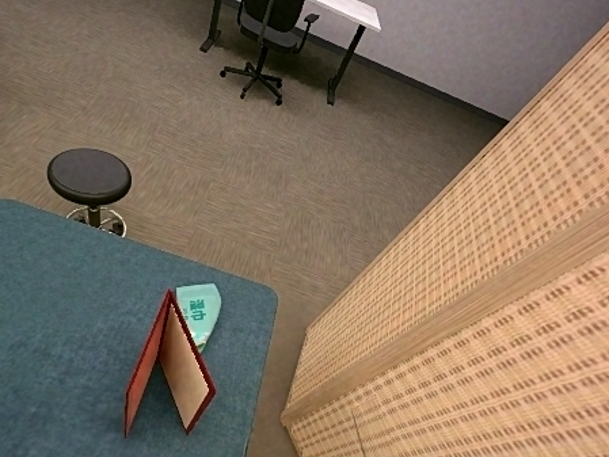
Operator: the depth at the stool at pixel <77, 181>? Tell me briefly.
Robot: Depth: 113.5 cm.
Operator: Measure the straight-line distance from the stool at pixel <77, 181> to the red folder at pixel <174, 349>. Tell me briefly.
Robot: Estimated: 99.2 cm.
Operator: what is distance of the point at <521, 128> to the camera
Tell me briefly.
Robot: Approximately 92.7 cm.
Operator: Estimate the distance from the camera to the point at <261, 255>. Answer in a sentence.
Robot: The camera is 193.2 cm from the point at <261, 255>.
